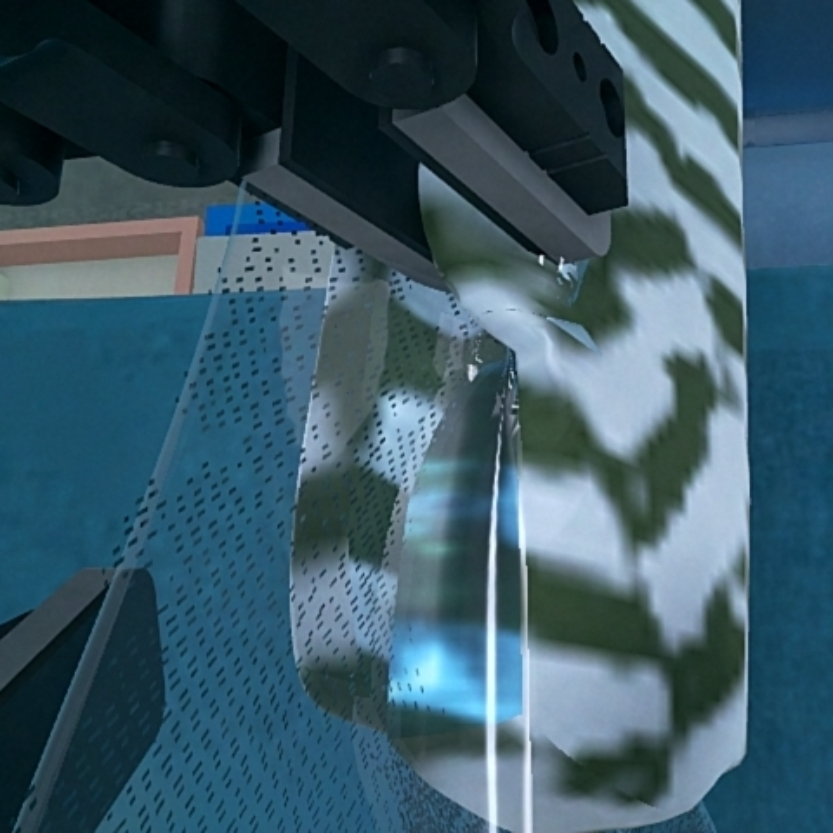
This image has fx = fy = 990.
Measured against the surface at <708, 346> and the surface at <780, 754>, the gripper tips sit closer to the surface at <708, 346>.
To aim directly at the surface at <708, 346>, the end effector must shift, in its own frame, up.
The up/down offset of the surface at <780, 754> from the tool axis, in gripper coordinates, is 14.3 cm down.
